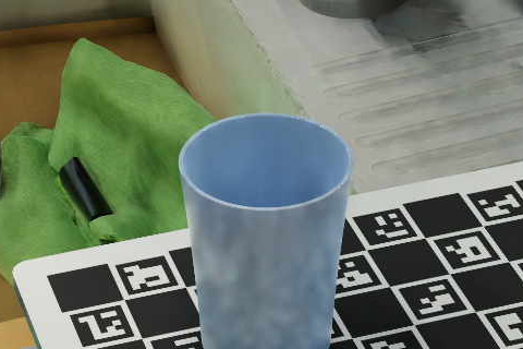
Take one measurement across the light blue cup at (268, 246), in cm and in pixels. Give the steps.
True span ≈ 4.3 cm
Edge pixels: (189, 236), (339, 256)
Span in pixels = √((339 − 189)² + (256 − 236)²) = 151 px
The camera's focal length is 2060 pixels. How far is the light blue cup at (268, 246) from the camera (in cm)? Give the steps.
Distance = focal length × true span / span in pixels = 2060 × 4.3 / 151 = 58.7 cm
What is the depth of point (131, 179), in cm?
87.6
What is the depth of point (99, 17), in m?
1.03
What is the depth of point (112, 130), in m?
0.90
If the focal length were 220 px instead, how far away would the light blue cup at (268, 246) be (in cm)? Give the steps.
Distance = focal length × true span / span in pixels = 220 × 4.3 / 151 = 6.3 cm
